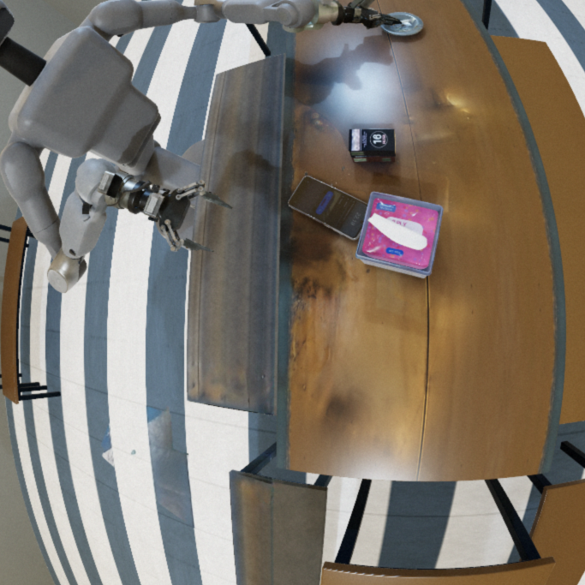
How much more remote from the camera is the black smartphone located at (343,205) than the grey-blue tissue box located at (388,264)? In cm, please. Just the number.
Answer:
10.9
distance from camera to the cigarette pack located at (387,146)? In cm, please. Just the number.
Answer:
55.5
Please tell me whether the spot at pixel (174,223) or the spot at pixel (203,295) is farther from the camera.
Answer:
spot at pixel (203,295)
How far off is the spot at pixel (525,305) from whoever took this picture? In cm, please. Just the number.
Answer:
48.3
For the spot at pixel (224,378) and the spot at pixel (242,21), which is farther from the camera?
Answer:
spot at pixel (224,378)
